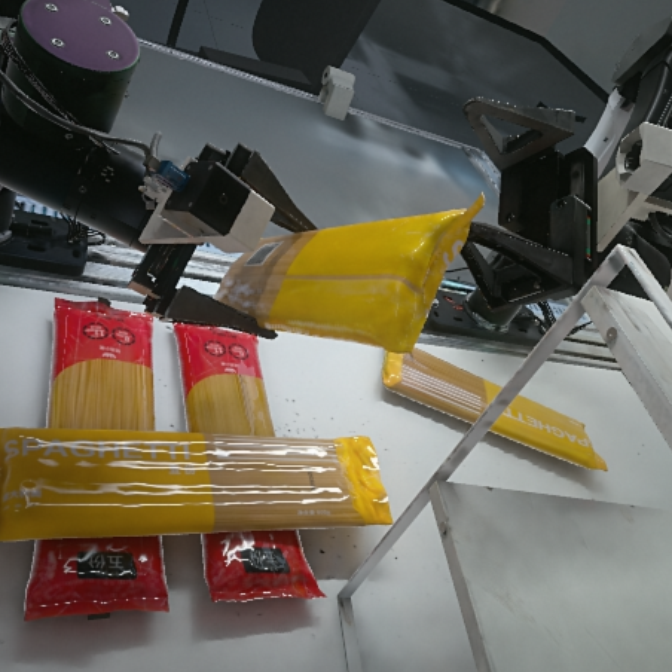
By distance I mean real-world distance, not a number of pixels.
<question>Estimate the distance that separates pixel (210, 89) and pixel (452, 651).</question>
<answer>93 cm.</answer>
<question>What depth does the camera see pixel (210, 89) at?</question>
<answer>113 cm.</answer>
<question>Between pixel (525, 445) and pixel (366, 565), what's the distance?</question>
<answer>31 cm.</answer>
<question>What's the camera's distance to pixel (366, 565)?</question>
<answer>51 cm.</answer>
<question>Not the pixel distance, the real one: how far is pixel (332, 613) from pixel (226, 214)?</question>
<answer>33 cm.</answer>
<question>How far away does pixel (525, 445) sit from the point where this was shot?</question>
<answer>76 cm.</answer>
<question>Camera-wise, pixel (226, 214) or pixel (253, 494), which is closer?</question>
<answer>Pixel (226, 214).</answer>
